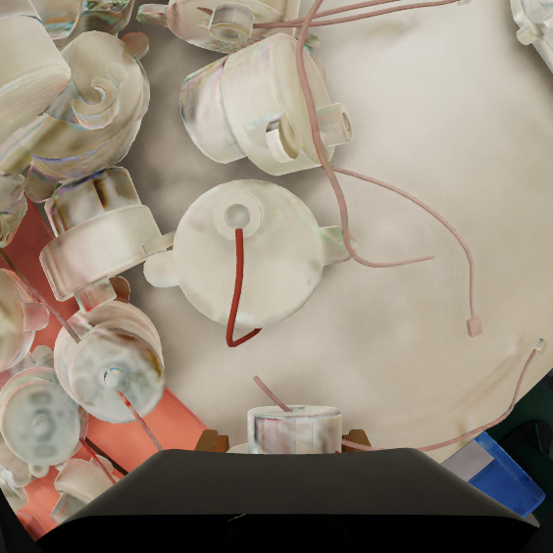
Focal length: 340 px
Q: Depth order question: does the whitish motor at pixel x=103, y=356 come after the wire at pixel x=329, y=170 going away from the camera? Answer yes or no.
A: yes
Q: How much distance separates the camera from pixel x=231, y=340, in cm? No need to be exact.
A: It's roughly 7 centimeters from the lens.
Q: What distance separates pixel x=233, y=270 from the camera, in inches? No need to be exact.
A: The depth is 3 inches.
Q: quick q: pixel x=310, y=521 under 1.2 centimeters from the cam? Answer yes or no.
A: no
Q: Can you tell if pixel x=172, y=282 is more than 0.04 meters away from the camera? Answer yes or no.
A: yes
